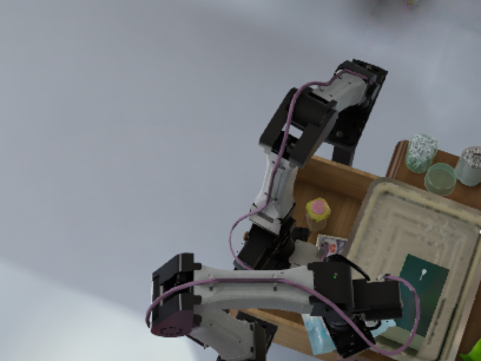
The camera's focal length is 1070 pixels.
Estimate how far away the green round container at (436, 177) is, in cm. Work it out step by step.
Physical span ≈ 6.0 cm
Edges: (426, 174), (455, 183)
Span in pixels = sqrt((455 - 426)^2 + (183 - 174)^2) = 30 px
Depth = focal length * physical span / span in pixels = 1070 * 6.0 / 30 = 214.0 cm
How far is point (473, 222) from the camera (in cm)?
213.3
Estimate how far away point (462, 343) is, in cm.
202.0
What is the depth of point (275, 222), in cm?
201.3
